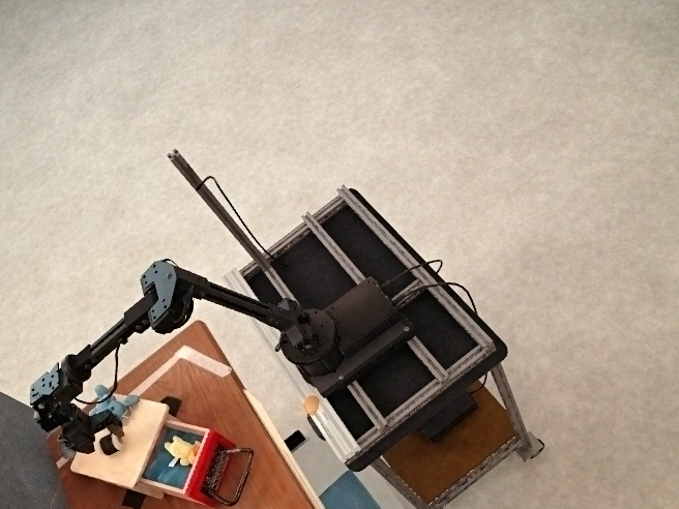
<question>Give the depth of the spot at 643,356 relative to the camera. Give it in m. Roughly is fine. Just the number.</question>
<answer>1.7</answer>
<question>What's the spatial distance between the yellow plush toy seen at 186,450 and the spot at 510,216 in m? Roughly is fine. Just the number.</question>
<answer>1.3</answer>
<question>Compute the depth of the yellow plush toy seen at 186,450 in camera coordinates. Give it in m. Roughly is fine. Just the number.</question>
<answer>1.2</answer>
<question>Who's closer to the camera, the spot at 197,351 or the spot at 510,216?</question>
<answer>spot at 197,351</answer>
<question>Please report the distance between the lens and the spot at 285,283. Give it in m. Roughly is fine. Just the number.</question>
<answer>1.4</answer>
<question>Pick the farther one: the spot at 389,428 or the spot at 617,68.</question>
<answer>spot at 617,68</answer>
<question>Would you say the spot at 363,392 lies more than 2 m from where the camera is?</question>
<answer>No.</answer>
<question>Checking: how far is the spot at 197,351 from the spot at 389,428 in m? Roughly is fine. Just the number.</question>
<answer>0.4</answer>
